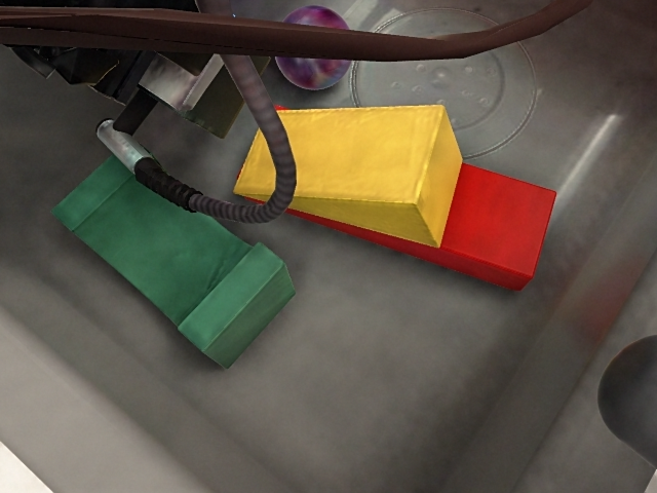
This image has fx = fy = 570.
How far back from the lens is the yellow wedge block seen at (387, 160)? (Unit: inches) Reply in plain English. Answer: It's about 5.8 inches away.
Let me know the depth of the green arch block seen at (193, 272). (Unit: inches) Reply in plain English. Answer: Around 6.5 inches.
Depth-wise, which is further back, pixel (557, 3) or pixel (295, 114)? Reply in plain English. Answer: It would be pixel (295, 114).
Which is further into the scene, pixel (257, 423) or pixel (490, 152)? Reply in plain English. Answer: That would be pixel (490, 152).
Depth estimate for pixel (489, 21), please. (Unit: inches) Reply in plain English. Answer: Depth: 8.1 inches.
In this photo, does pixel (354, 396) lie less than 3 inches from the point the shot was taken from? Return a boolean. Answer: false
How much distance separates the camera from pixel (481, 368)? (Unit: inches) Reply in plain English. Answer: It's about 6.3 inches away.
